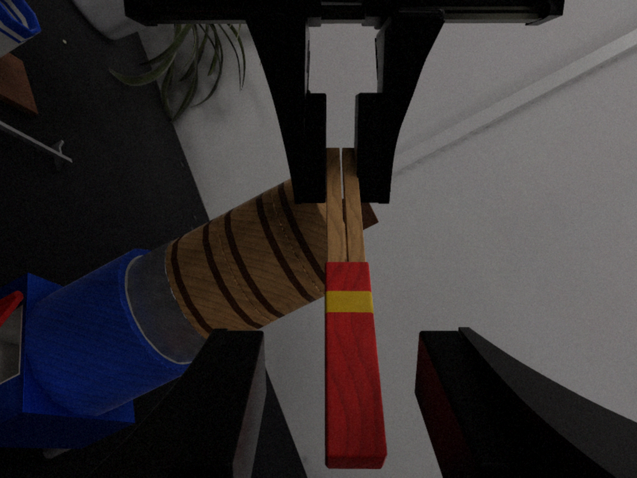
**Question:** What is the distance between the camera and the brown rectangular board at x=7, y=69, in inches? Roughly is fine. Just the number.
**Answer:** 18

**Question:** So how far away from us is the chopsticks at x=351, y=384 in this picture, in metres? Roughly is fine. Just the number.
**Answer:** 0.11

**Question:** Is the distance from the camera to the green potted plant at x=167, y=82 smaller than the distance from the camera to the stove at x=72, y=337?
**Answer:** No

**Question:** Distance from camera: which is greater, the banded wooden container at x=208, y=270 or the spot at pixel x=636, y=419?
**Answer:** spot at pixel x=636, y=419

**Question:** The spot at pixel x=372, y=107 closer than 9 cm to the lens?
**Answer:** No

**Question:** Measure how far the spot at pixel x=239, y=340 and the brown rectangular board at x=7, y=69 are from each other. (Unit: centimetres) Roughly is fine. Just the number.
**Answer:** 50

